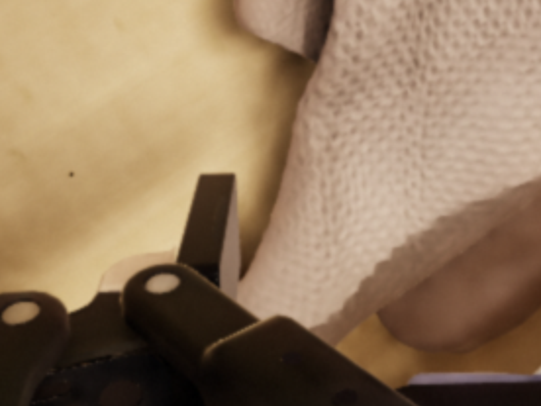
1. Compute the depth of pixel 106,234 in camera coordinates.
Pixel 106,234 appears at a camera distance of 27.3cm.
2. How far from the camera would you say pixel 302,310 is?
The camera is separated from pixel 302,310 by 27.9cm.
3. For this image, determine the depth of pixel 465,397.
The range from the camera to pixel 465,397 is 9.6cm.
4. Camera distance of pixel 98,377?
Pixel 98,377 is at a depth of 11.2cm.
